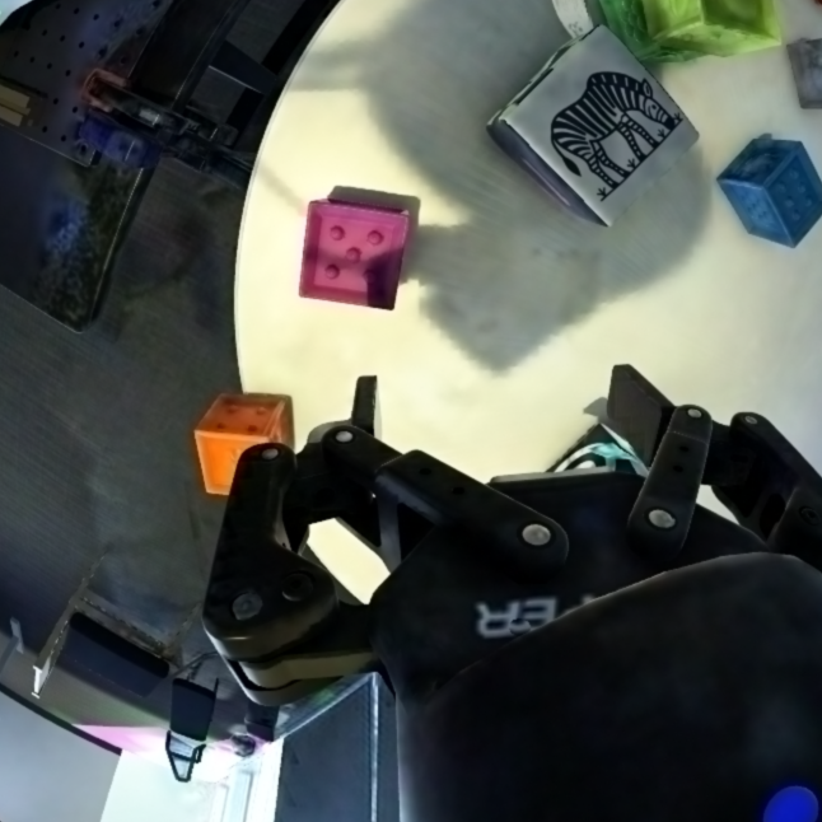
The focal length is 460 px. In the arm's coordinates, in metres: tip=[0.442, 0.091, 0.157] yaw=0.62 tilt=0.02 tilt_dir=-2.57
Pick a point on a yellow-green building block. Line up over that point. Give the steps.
Yellow-green building block: pixel (722, 13)
Where the gripper would land: (454, 288)
Gap right in the image ≈ 0.126 m
Gap up in the image ≈ 0.173 m
Image right, in the arm's axes = (cos(yaw), sin(yaw)) = (cos(0.62), sin(0.62)) = (0.814, 0.581)
Image up, in the arm's axes = (-sin(yaw), cos(yaw)) = (-0.581, 0.814)
Move = gap right × image right + gap up × image up = 0.126 × (0.814, 0.581) + 0.173 × (-0.581, 0.814) = (0.002, 0.214) m
New position = tip + move = (0.442, 0.091) + (0.002, 0.214) = (0.444, 0.305) m
Distance to move = √(0.002² + 0.214²) = 0.214 m
Lined up already (within 0.02 m)? 0.214 ≥ 0.02, so no
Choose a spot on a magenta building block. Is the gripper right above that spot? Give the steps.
Magenta building block: pixel (358, 262)
Where the gripper would land: (454, 288)
Gap right in the image ≈ -0.056 m
Gap up in the image ≈ 0.030 m
Image right, in the arm's axes = (cos(yaw), sin(yaw)) = (cos(0.62), sin(0.62)) = (0.814, 0.581)
Image up, in the arm's axes = (-sin(yaw), cos(yaw)) = (-0.581, 0.814)
Move = gap right × image right + gap up × image up = -0.056 × (0.814, 0.581) + 0.030 × (-0.581, 0.814) = (-0.063, -0.008) m
New position = tip + move = (0.442, 0.091) + (-0.063, -0.008) = (0.379, 0.083) m
Distance to move = √((-0.063)² + (-0.008)²) = 0.064 m
Lined up (within 0.02 m)? 0.064 ≥ 0.02, so no
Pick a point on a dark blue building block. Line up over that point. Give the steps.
Dark blue building block: pixel (775, 200)
Where the gripper would land: (454, 288)
Gap right in the image ≈ 0.215 m
Gap up in the image ≈ 0.081 m
Image right, in the arm's axes = (cos(yaw), sin(yaw)) = (cos(0.62), sin(0.62)) = (0.814, 0.581)
Image up, in the arm's axes = (-sin(yaw), cos(yaw)) = (-0.581, 0.814)
Move = gap right × image right + gap up × image up = 0.215 × (0.814, 0.581) + 0.081 × (-0.581, 0.814) = (0.128, 0.191) m
New position = tip + move = (0.442, 0.091) + (0.128, 0.191) = (0.570, 0.282) m
Distance to move = √(0.128² + 0.191²) = 0.230 m
Lined up already (within 0.02 m)? 0.230 ≥ 0.02, so no
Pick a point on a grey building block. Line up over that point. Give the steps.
Grey building block: pixel (818, 92)
Where the gripper would land: (454, 288)
Gap right in the image ≈ 0.291 m
Gap up in the image ≈ 0.180 m
Image right, in the arm's axes = (cos(yaw), sin(yaw)) = (cos(0.62), sin(0.62)) = (0.814, 0.581)
Image up, in the arm's axes = (-sin(yaw), cos(yaw)) = (-0.581, 0.814)
Move = gap right × image right + gap up × image up = 0.291 × (0.814, 0.581) + 0.180 × (-0.581, 0.814) = (0.132, 0.316) m
New position = tip + move = (0.442, 0.091) + (0.132, 0.316) = (0.574, 0.407) m
Distance to move = √(0.132² + 0.316²) = 0.342 m
Lined up already (within 0.02 m)? 0.342 ≥ 0.02, so no
